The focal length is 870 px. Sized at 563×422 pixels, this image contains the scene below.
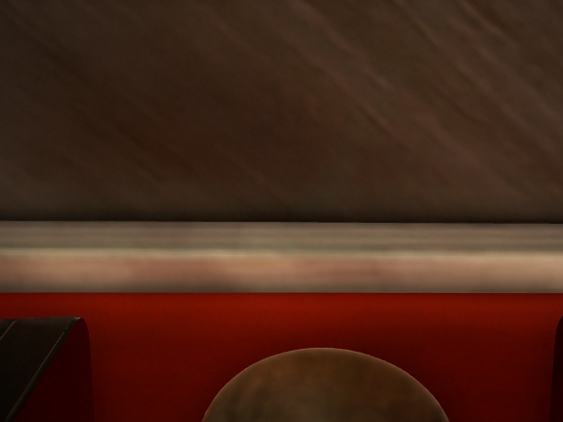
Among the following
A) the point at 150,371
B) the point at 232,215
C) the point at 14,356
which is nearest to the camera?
the point at 14,356

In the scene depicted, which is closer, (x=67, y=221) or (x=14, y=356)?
(x=14, y=356)

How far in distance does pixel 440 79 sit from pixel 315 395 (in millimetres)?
59

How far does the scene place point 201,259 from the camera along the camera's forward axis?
0.409 ft

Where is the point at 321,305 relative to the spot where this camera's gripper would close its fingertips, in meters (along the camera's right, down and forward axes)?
(0.002, -0.005, 0.039)

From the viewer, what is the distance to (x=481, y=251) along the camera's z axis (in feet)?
0.408

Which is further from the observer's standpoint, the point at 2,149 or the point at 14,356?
the point at 2,149

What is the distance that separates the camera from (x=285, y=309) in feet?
0.403

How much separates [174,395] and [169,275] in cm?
2.3

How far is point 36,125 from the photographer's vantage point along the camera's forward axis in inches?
4.90

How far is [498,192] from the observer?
0.425 feet

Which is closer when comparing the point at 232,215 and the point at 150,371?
the point at 150,371

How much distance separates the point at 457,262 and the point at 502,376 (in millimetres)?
20

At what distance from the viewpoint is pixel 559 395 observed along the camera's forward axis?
0.080m

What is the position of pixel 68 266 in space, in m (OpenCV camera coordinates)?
(-0.030, 0.008, 0.125)

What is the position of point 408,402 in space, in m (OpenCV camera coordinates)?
(0.011, 0.017, 0.077)

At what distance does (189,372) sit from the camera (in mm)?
112

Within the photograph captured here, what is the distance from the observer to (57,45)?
0.118m

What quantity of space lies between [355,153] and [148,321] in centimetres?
3.8

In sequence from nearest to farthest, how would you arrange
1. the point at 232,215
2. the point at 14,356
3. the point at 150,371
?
the point at 14,356 → the point at 150,371 → the point at 232,215

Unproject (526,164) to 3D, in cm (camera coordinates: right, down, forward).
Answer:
(3.6, -0.7, 12.7)

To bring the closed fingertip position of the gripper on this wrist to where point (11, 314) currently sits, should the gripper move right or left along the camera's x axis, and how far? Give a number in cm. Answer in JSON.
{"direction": "left", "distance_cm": 4.1}

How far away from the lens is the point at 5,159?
12.7cm

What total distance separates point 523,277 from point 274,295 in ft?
0.118

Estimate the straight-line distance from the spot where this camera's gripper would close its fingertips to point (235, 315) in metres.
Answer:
0.039

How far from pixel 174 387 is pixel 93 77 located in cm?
4.4
